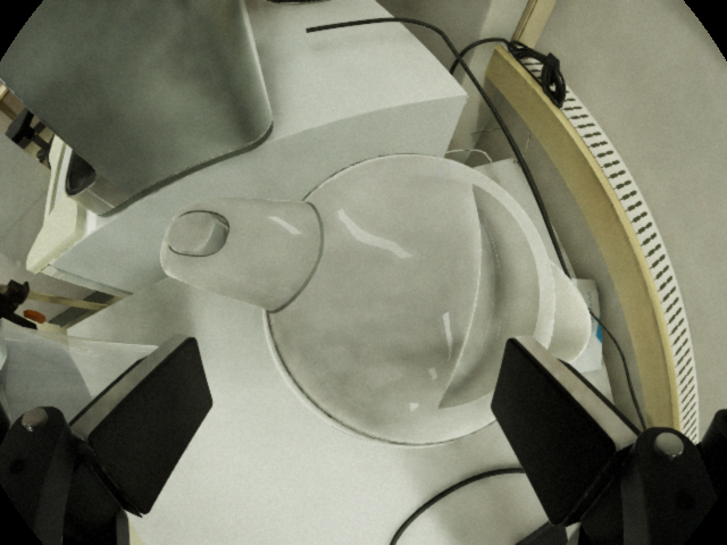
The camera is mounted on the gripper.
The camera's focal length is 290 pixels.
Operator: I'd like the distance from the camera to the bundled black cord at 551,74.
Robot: 0.21 m
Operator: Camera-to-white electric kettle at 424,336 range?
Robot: 0.07 m
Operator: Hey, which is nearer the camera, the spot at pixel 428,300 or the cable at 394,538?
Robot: The spot at pixel 428,300
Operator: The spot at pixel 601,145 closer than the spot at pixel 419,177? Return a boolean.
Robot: False
